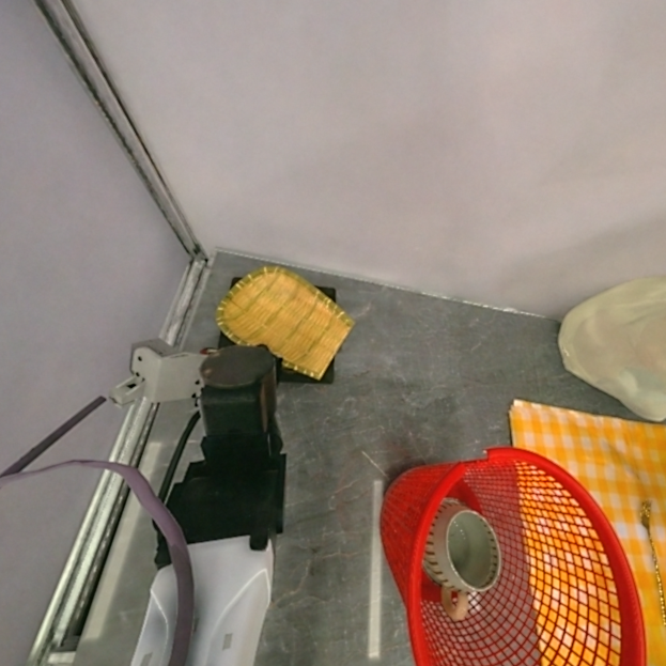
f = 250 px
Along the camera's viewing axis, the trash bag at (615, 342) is 461 mm out.
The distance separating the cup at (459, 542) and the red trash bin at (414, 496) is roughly 179 mm.
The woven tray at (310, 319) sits 482 mm from the camera.
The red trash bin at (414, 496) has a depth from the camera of 285 mm.
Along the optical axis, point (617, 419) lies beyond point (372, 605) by 161 mm.
